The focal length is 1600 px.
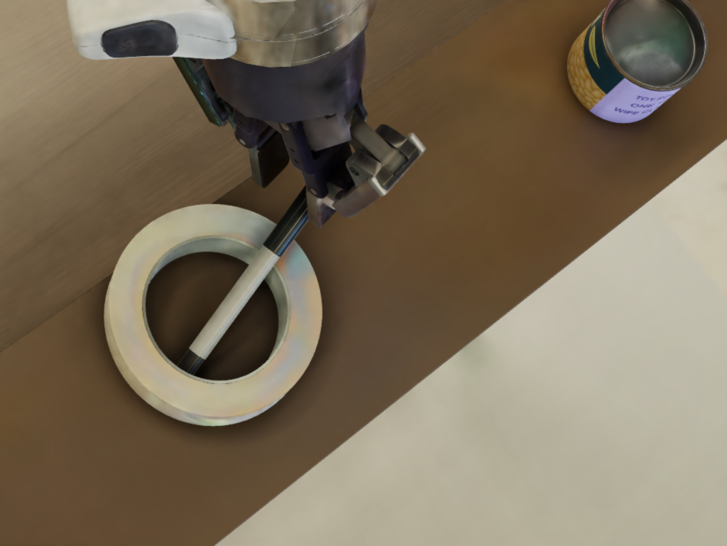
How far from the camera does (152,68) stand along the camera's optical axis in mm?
1024

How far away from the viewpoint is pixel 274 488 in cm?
84.1

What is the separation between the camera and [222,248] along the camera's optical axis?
0.86 m

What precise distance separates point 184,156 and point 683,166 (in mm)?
310

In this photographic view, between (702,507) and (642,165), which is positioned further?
(702,507)

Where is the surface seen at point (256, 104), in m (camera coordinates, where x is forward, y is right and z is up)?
(0.698, -0.047, 0.073)

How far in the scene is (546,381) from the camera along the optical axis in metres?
1.79

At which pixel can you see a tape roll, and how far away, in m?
[204,229], 0.842 m

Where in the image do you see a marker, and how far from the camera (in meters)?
[246, 290], 0.835 meters

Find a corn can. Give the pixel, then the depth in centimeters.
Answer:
(623,61), 90.3 centimeters

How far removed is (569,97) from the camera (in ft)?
3.10

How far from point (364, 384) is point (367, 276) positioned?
0.06 metres

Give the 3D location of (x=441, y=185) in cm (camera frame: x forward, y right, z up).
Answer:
(90.9, 4.5, 5.0)

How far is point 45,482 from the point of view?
0.81 meters

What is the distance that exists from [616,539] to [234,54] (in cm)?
122.0

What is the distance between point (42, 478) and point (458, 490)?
38.19 inches

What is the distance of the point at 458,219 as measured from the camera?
35.69 inches

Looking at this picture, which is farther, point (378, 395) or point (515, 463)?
point (515, 463)

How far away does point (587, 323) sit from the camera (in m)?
1.82

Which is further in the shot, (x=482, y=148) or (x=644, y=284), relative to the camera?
(x=644, y=284)
